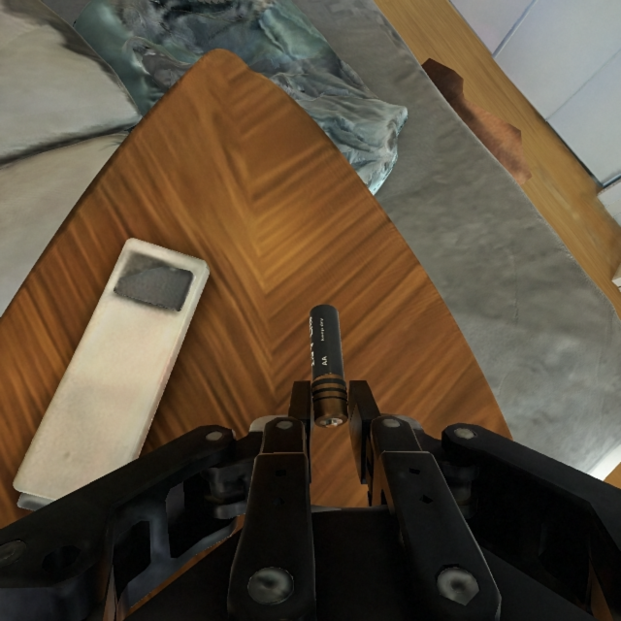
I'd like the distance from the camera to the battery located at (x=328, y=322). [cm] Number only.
16.9
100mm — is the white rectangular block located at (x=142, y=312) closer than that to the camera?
no
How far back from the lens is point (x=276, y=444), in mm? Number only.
100
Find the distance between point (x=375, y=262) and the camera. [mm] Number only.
265
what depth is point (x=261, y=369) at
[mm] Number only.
227
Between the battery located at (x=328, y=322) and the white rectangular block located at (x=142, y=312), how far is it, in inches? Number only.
4.0
